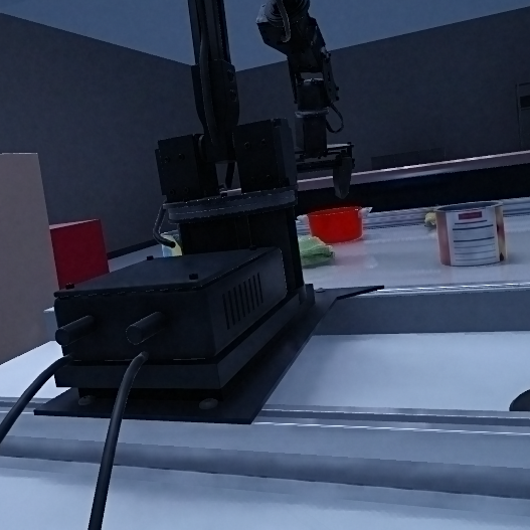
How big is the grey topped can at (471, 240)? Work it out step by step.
Physical span ≈ 5.6 cm
Endpoints: (468, 211), (474, 266)
Apparent span = √((474 − 468)² + (266 − 211)²) = 55 px
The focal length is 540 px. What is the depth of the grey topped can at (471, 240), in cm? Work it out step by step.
Distance = focal length × physical span / apparent span = 540 × 5.6 / 55 = 55.0 cm
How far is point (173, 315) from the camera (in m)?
0.254
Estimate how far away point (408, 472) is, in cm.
22.5
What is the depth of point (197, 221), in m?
0.357
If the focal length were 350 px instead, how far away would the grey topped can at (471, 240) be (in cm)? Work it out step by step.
Distance = focal length × physical span / apparent span = 350 × 5.6 / 55 = 35.6 cm
